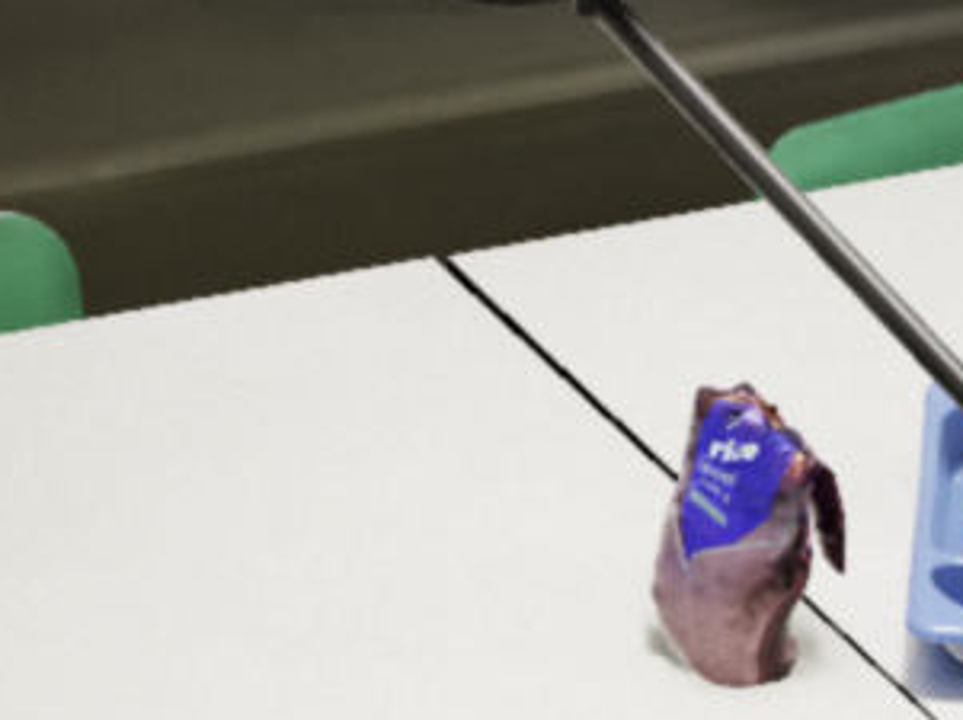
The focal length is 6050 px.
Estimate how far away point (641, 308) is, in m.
3.982
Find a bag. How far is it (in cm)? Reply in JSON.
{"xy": [715, 564], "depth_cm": 348.3}
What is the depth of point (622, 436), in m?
3.806
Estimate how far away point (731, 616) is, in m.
3.482
